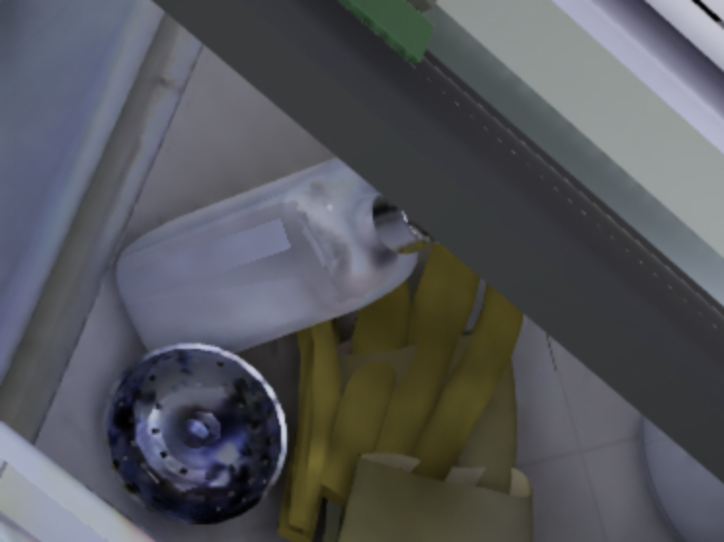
Q1. Could you tell me whether the sink strainer at pixel (198, 402) would fit into a gap 0.21 feet wide?
A1. No.

